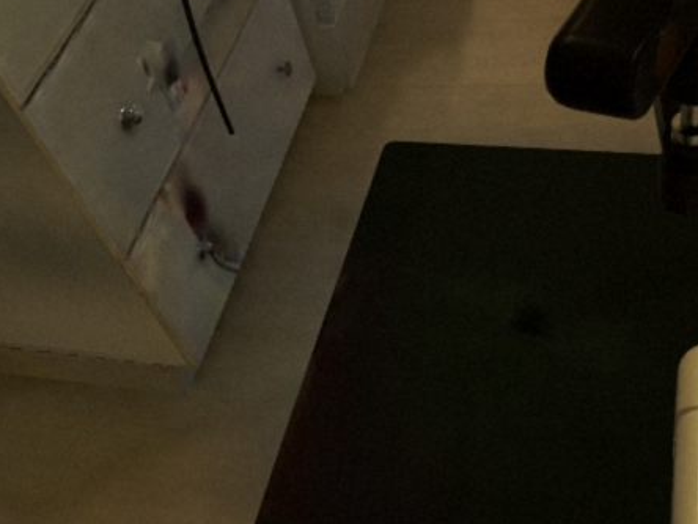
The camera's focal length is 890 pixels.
Please tell me the depth of pixel 176,491 as seen from the camera. Report lengths in m. Tell me briefly.

Roughly 1.54 m.

What depth does the camera see pixel 579,348 at in m? Answer in a sentence.

Its depth is about 1.52 m.

how far is pixel 318,420 from pixel 156,238 in real life
Report lengths in m. Tell me briefly.

About 0.43 m apart.

which one is more distant pixel 135,224 or pixel 672,49
Answer in a sentence.

That's pixel 135,224.

